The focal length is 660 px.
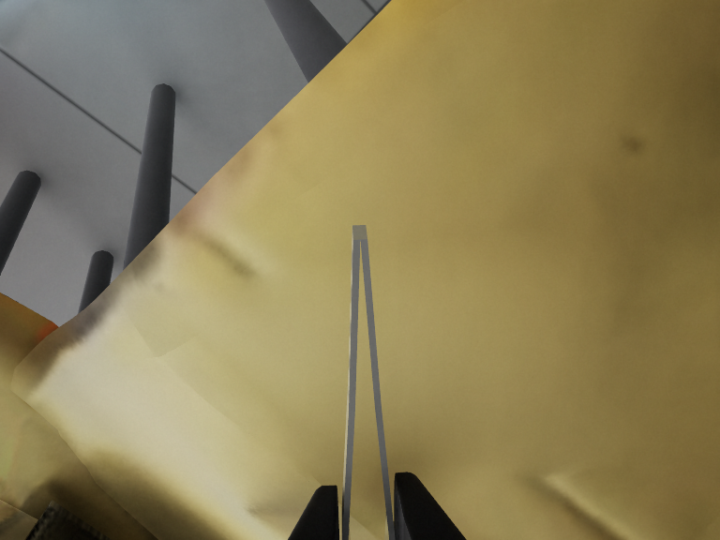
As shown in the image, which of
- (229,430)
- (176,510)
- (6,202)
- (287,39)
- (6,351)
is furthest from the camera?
(6,202)

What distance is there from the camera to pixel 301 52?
38.4cm

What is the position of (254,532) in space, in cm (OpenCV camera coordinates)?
(-3.4, 8.5, 21.3)

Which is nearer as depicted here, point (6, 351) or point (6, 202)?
point (6, 351)

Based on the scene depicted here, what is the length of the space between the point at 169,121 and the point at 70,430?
603mm

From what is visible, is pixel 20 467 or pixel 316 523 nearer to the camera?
pixel 316 523

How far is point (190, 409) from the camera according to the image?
170mm

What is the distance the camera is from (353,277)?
8.3 centimetres

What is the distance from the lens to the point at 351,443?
9.2 cm

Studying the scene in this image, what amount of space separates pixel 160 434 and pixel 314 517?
4.39 inches

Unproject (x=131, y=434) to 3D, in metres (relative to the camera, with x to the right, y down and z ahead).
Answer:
(-0.068, 0.049, 0.196)

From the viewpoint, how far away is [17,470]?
0.20 m

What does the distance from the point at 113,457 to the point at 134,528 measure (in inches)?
1.19

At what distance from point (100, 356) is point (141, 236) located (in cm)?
35.5

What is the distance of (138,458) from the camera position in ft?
0.67

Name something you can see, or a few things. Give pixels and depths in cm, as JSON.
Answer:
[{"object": "silver tweezers", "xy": [353, 312], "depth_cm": 8.5}]

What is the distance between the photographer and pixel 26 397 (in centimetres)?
19.6

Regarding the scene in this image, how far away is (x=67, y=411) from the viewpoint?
19.7cm
